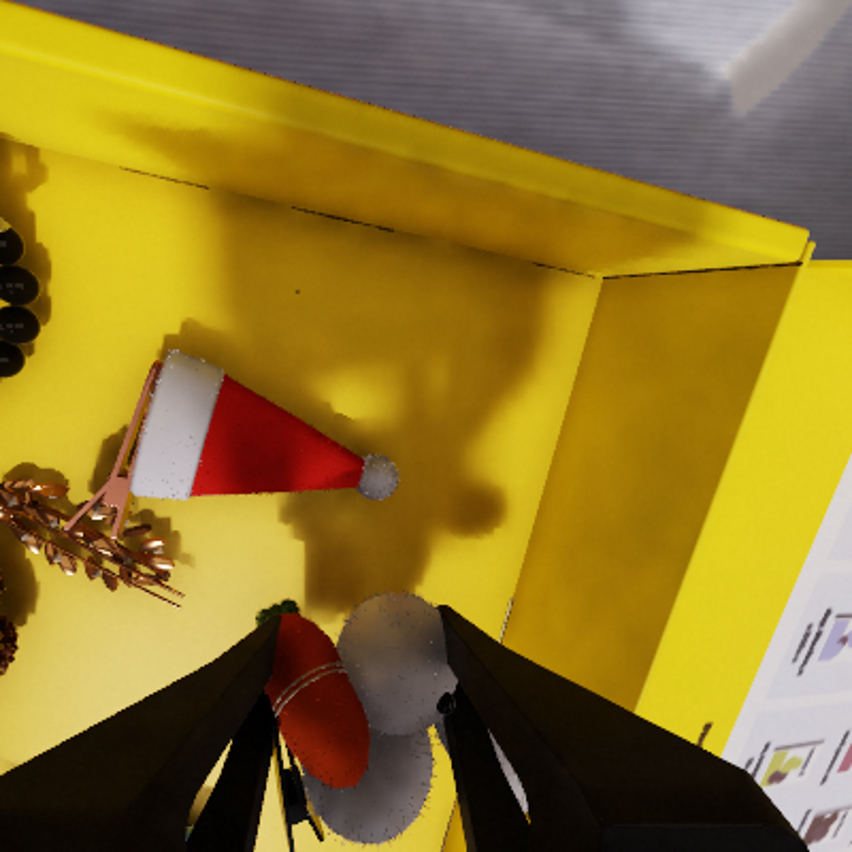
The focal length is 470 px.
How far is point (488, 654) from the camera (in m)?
0.083
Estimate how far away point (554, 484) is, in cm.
14.7
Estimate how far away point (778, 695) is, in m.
0.122
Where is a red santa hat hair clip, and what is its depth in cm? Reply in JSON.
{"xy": [220, 450], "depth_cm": 11.6}
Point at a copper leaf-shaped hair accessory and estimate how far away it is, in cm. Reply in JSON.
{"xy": [90, 565], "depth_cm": 12.5}
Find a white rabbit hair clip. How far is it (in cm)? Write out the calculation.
Location: (318, 689)
Opposite edges: (273, 731), (453, 708)
Size in pixels = √((453 - 273)² + (731 - 708)²) = 181 px
True size ≈ 3.8 cm
Depth = focal length · true size / size in pixels = 470 · 3.8 / 181 = 9.9 cm
